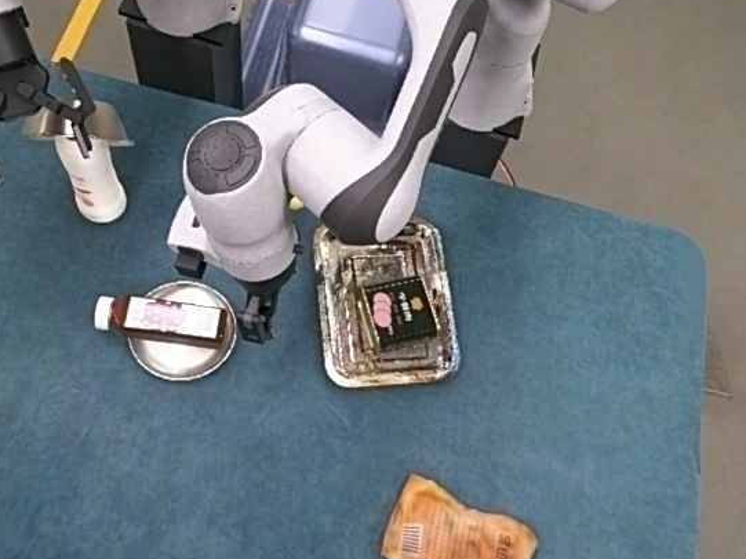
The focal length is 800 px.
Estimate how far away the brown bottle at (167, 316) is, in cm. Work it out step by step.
Physical span ~ 5.7 cm
Edges: (164, 343), (170, 300)
Apparent span = sqrt((170 - 164)**2 + (343 - 300)**2) = 43 px
Depth = focal length * physical span / apparent span = 800 * 5.7 / 43 = 106.0 cm
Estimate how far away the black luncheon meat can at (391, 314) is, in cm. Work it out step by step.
Physical span ~ 10.5 cm
Edges: (362, 322), (432, 305)
Apparent span = sqrt((432 - 362)**2 + (322 - 305)**2) = 72 px
Depth = focal length * physical span / apparent span = 800 * 10.5 / 72 = 116.7 cm
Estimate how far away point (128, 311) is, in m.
1.032
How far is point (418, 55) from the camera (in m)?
0.687
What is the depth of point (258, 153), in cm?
69.2
